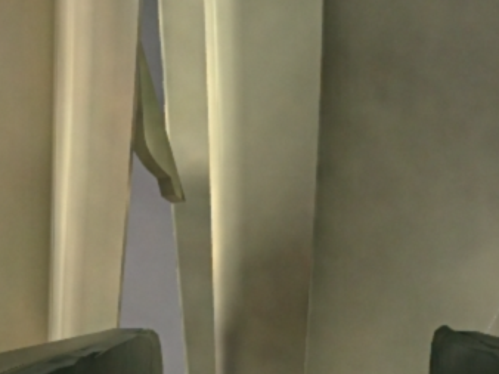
How far should the end effector advance along its axis to be level with the spot at pixel (93, 119)? Reply in plain English.
Around 0.010 m to go.

My fingers vs the spot at pixel (93, 119): how far apart, left to right? Reply in plain English.
Just about 0.023 m left.

Does the hand have to go higher or lower in its camera image to point at the spot at pixel (93, 119)? Reply in plain English.
Up, as the camera sees it.

